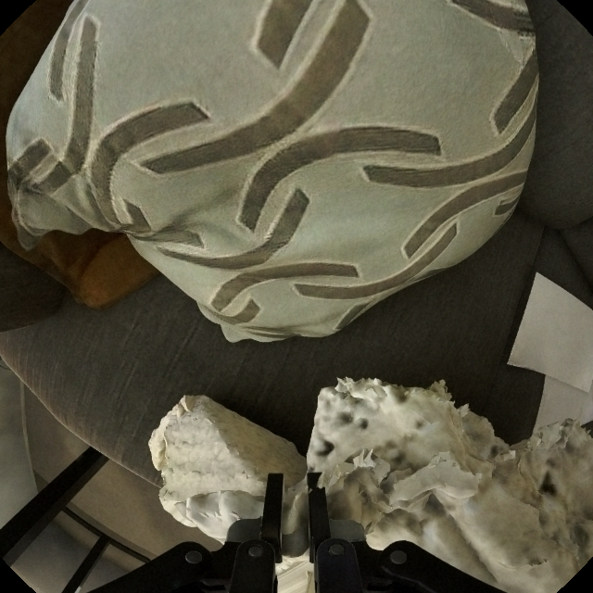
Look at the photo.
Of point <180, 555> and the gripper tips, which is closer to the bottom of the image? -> point <180, 555>
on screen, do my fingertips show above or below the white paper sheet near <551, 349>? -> below
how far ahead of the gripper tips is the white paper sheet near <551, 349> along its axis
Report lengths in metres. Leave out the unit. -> 0.186
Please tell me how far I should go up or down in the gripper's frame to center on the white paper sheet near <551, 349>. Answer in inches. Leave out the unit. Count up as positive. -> -0.8
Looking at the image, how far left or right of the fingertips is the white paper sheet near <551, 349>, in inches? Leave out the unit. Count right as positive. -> +15.9
